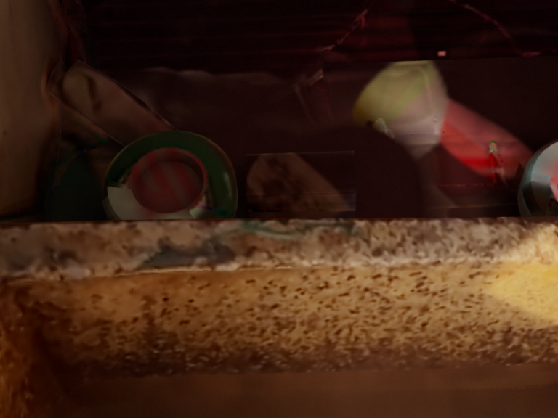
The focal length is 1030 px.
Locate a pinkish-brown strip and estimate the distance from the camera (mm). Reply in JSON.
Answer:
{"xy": [82, 88], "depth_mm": 756}

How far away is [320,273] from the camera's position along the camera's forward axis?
556 millimetres

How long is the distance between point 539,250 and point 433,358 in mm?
105

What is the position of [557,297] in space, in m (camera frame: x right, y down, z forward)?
(0.155, 0.049, 0.575)

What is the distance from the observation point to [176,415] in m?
0.616

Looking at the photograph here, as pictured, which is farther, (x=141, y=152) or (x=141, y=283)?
(x=141, y=152)

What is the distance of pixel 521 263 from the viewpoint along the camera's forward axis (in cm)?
55.2

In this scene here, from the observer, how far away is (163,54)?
0.825 meters

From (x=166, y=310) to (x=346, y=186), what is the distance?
0.656 feet

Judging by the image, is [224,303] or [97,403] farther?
[97,403]

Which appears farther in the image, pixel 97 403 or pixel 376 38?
pixel 376 38

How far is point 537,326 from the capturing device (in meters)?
0.596

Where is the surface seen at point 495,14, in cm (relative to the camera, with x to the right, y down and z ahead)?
(16.6, -15.0, 79.4)

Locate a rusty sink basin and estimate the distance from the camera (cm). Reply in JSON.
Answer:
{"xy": [217, 277], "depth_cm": 55.6}

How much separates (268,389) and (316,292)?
88 mm

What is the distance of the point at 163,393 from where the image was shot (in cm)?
62.3

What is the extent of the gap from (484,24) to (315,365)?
1.076ft

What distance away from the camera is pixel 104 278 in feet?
1.814

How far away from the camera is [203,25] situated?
797 mm
